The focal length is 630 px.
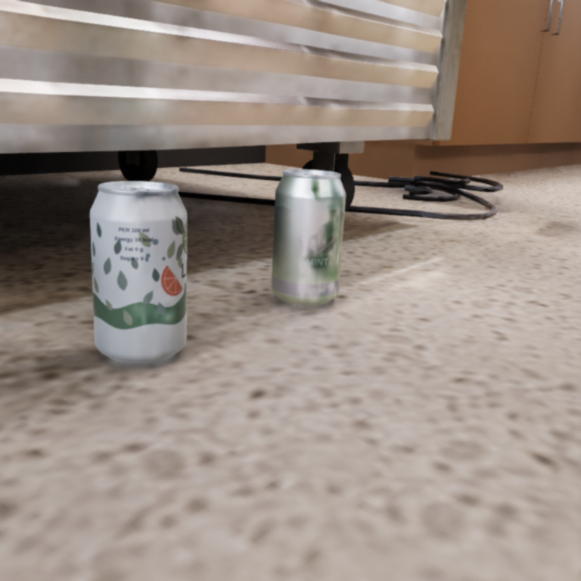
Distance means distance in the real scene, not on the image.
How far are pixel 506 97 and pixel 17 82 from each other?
1.65m

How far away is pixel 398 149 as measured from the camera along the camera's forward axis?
167.8 centimetres

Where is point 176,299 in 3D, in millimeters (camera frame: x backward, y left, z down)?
(-439, 80, 6)

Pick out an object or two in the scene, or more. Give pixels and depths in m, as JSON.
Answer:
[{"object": "white soda can", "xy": [148, 333], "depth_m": 0.431}, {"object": "green can", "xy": [310, 217], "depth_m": 0.561}]

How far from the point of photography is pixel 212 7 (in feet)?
1.98

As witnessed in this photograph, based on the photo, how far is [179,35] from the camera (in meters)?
0.57

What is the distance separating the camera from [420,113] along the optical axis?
0.93 m

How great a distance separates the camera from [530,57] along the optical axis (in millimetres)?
1911

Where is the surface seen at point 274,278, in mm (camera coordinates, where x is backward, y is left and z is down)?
(-598, 15, -11)

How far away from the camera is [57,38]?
19.38 inches

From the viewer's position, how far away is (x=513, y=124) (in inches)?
75.76

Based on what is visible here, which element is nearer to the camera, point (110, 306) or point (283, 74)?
point (110, 306)

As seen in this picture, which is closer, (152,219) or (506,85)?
(152,219)

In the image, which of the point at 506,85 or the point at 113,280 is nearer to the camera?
the point at 113,280

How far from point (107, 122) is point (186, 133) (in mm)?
91

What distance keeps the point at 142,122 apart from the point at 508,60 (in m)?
1.53

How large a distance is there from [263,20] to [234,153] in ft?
4.08

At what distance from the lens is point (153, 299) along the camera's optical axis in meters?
0.42
